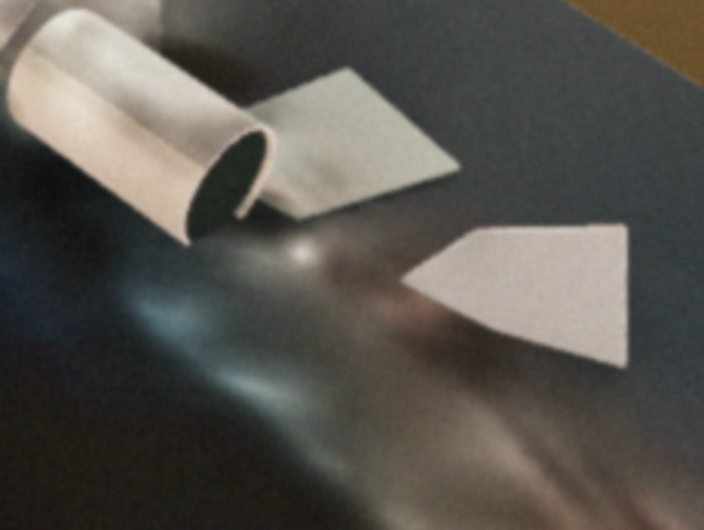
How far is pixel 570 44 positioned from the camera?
0.302 metres

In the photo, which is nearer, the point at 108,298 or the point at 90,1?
the point at 108,298

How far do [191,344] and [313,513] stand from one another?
0.121 feet

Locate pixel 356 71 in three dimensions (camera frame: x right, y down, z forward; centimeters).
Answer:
(0.1, -4.4, 27.0)

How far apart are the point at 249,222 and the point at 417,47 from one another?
81mm

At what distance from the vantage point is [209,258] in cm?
21.5

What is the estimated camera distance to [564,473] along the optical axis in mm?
200

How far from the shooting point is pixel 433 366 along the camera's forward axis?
210mm

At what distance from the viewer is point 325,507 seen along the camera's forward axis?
18.3cm

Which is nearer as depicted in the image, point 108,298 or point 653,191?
point 108,298

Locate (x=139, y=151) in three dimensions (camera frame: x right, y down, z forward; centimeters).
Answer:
(-3.7, -2.0, 20.3)

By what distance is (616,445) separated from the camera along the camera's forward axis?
0.207m

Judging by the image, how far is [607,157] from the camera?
10.62 inches

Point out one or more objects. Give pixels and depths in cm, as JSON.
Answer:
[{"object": "roll", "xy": [84, 111], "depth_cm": 20.7}, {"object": "paper", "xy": [338, 148], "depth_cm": 24.5}]

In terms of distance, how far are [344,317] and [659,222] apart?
8.2 cm

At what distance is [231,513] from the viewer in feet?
0.582

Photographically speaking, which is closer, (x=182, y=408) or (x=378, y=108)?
(x=182, y=408)
